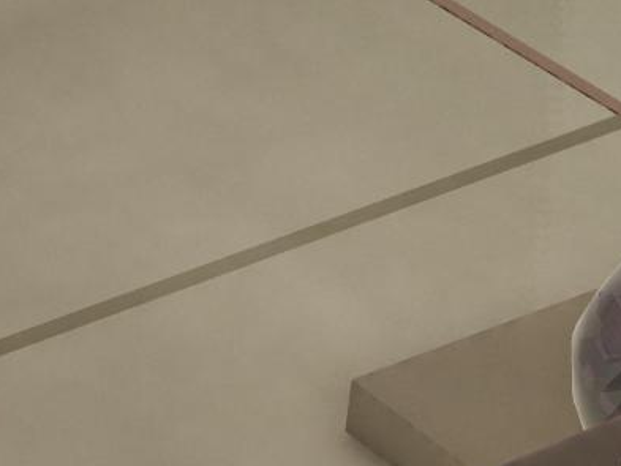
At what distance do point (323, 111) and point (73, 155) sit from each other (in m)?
0.045

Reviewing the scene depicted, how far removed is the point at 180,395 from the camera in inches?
23.89

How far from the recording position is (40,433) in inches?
23.47

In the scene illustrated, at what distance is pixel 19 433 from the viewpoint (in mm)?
596

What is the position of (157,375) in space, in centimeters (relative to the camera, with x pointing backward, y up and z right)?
(-61.1, -2.1, -2.3)

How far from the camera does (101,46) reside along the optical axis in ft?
2.295

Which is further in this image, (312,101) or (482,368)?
(312,101)

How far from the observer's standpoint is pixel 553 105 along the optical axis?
691 millimetres

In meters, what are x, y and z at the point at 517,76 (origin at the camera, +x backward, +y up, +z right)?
(-0.699, 0.027, 0.036)

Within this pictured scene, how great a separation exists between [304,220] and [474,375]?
0.066 m

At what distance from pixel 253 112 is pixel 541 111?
0.161ft

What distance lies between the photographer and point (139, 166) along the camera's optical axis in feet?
2.181

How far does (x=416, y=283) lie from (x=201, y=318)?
0.118 ft

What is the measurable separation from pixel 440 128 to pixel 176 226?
0.056 metres

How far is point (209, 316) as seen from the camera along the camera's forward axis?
24.66 inches

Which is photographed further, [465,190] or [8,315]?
[465,190]

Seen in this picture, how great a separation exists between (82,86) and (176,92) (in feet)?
0.052

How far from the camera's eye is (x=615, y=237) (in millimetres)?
654

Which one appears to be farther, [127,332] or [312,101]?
[312,101]

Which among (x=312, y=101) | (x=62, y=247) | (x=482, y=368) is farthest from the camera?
(x=312, y=101)

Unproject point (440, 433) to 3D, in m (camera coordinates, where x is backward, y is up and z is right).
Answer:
(-0.583, -0.029, 0.019)

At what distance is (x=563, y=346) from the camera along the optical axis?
0.605 m

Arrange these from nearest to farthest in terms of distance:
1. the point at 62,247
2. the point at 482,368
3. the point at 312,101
the point at 482,368 → the point at 62,247 → the point at 312,101
